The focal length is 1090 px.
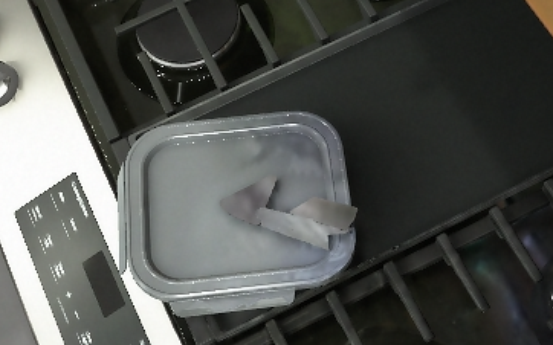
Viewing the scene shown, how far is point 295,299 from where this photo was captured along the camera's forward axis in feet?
3.250

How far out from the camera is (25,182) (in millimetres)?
1127

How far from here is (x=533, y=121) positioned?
1.045 m

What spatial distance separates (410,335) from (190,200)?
24.6cm

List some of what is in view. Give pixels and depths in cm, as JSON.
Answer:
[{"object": "food container", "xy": [313, 223], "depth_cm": 95.3}]

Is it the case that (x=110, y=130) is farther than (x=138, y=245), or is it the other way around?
(x=110, y=130)

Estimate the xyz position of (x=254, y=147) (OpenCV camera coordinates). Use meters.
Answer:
(-0.020, -0.023, 1.009)

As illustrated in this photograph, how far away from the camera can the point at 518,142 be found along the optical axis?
1.038 m

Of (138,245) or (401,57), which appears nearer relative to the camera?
(138,245)

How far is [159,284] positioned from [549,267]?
14.73 inches

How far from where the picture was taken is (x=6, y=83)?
3.784 feet

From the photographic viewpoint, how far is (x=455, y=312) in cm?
103.8

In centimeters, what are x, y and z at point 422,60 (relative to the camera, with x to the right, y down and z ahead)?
(14.7, -11.3, 109.1)

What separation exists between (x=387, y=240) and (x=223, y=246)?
0.158 metres

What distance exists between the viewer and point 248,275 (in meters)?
0.937

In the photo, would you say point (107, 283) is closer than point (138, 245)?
No

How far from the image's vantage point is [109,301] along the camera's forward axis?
1.046 m

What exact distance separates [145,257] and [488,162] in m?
0.335
